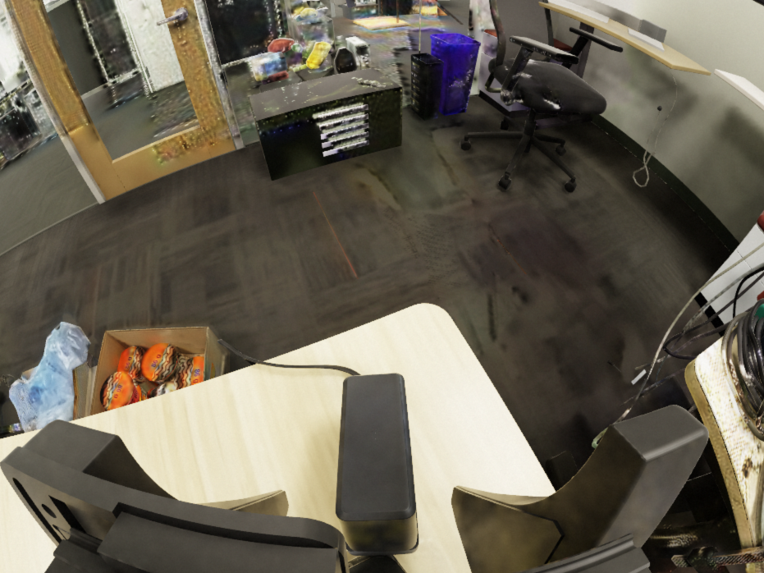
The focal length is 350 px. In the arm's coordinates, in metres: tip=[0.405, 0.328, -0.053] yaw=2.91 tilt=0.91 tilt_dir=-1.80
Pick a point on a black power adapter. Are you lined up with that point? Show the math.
Black power adapter: at (381, 405)
Going straight down, the gripper lands at: (370, 499)
Offset right in the image ≈ 0.007 m
Offset up in the image ≈ 0.042 m
Image right, in the arm's axes = (cos(yaw), sin(yaw)) = (cos(2.91), sin(2.91)) = (-0.973, 0.230)
Image up, in the arm's axes = (-sin(yaw), cos(yaw)) = (-0.230, -0.973)
Move = offset right * image right + offset up * image up = 0.007 * (-0.973, 0.230) + 0.042 * (-0.230, -0.973) = (-0.016, -0.039) m
New position = tip + move = (0.405, 0.328) + (-0.016, -0.039) = (0.389, 0.289) m
Distance to move = sqrt((-0.016)^2 + (-0.039)^2) = 0.042 m
Lined up (within 0.02 m)? 0.042 >= 0.02, so no
